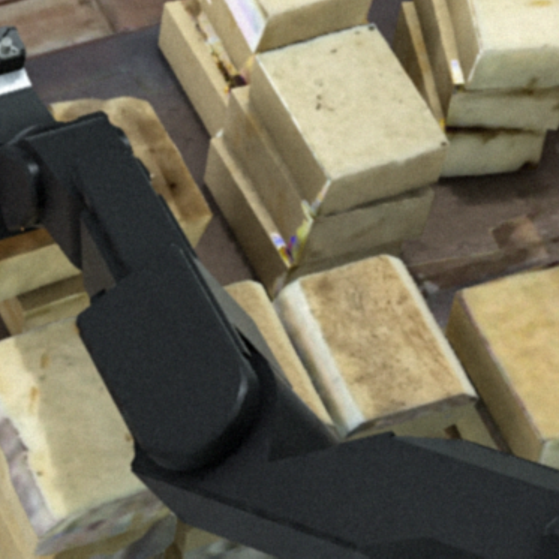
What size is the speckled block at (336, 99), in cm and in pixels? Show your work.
Physical size: about 13.0 cm
Endpoints: (303, 42), (390, 194)
Apparent size = sqrt((390 - 303)^2 + (194 - 42)^2) = 175 px
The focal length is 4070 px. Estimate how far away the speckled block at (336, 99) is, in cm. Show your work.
Depth = focal length * physical size / apparent size = 4070 * 13.0 / 175 = 302.3 cm
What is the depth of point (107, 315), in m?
2.503
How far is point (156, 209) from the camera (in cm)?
259.6
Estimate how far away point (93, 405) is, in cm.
269.1
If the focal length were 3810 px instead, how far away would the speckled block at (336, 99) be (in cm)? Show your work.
Depth = focal length * physical size / apparent size = 3810 * 13.0 / 175 = 283.0 cm
